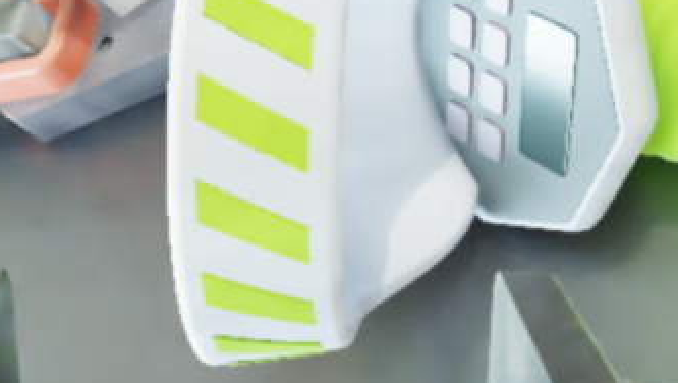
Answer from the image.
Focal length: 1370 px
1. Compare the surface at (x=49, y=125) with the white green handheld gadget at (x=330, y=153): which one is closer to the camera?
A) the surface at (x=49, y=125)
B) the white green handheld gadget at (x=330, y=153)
B
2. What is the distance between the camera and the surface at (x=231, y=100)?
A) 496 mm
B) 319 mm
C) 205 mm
C
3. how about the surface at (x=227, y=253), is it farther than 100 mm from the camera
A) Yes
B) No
A
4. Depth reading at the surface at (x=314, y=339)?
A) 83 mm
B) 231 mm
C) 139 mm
B
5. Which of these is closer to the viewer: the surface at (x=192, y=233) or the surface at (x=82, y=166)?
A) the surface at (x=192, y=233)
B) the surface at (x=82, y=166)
A
